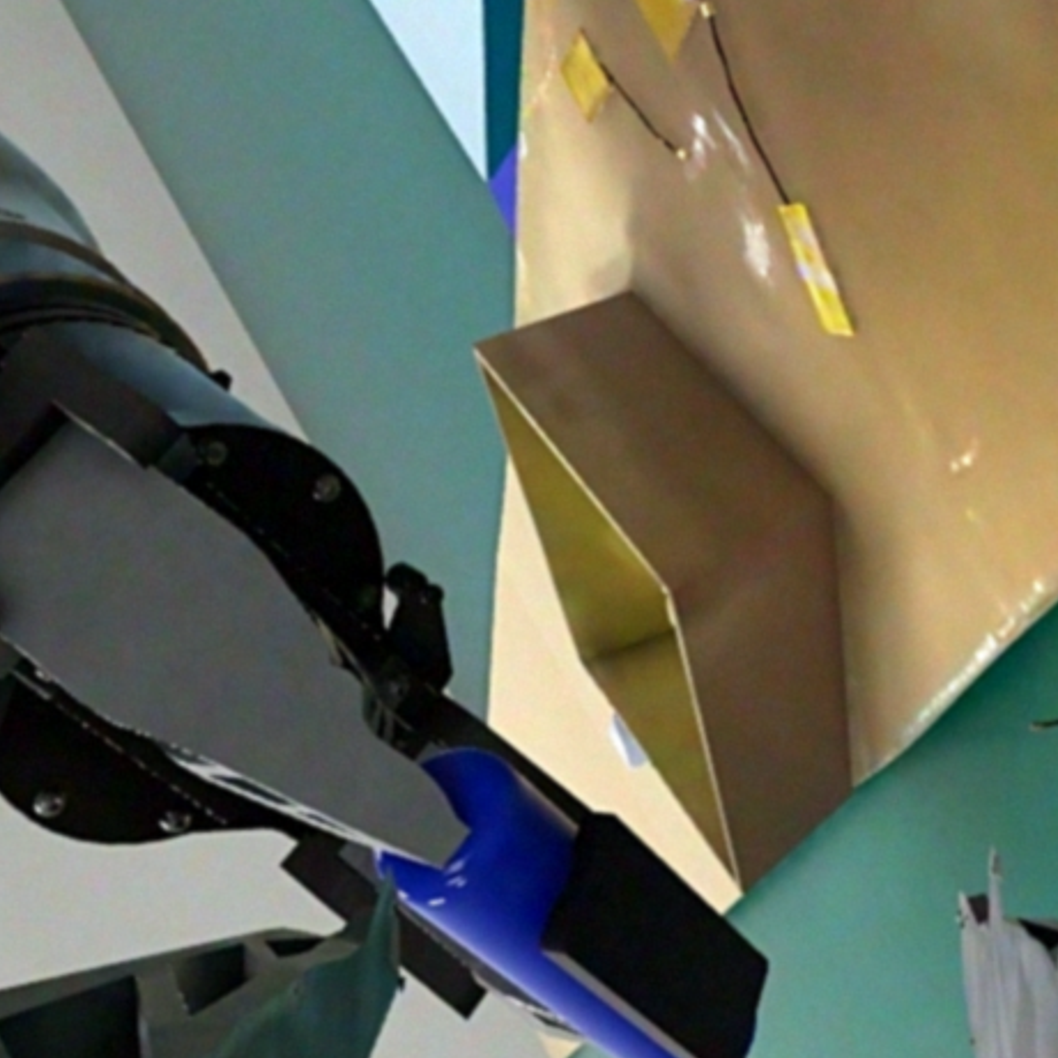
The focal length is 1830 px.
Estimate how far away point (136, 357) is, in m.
0.290
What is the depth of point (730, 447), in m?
0.631
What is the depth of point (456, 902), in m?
0.186
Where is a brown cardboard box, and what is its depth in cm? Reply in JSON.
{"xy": [647, 417], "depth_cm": 64.5}
